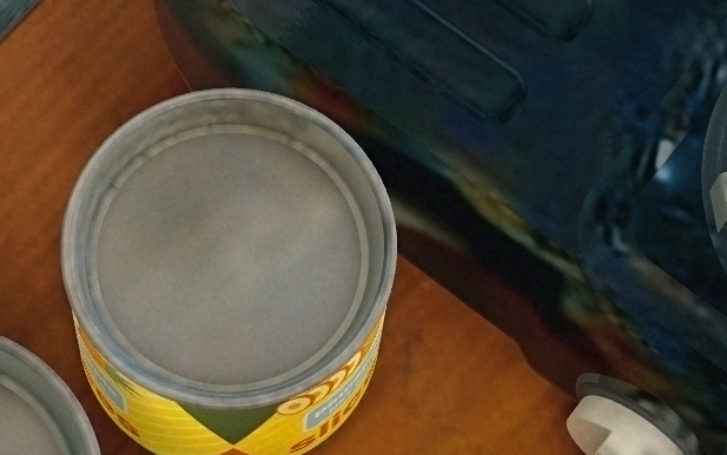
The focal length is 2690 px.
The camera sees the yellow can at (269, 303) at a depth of 21.0 inches.
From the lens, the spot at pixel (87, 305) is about 20.7 inches away.
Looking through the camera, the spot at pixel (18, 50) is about 23.7 inches away.
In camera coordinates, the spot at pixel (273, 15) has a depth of 22.0 inches.
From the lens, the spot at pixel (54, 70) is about 23.6 inches away.
